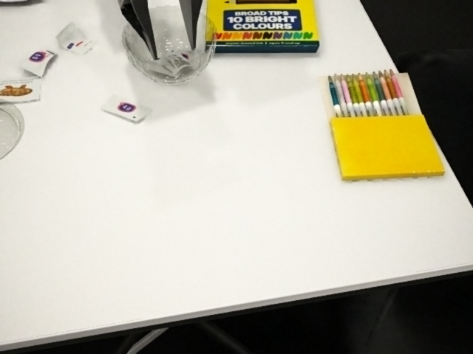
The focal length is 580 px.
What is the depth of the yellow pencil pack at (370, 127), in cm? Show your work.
Real size ~ 12.5 cm
Edge pixels: (332, 137), (424, 115)
Apparent size = sqrt((424 - 332)**2 + (137 - 115)**2) = 95 px
Distance = focal length * real size / apparent size = 580 * 12.5 / 95 = 76.3 cm
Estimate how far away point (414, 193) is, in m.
0.678
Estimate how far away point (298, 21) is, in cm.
84.7
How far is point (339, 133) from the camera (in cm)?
72.2
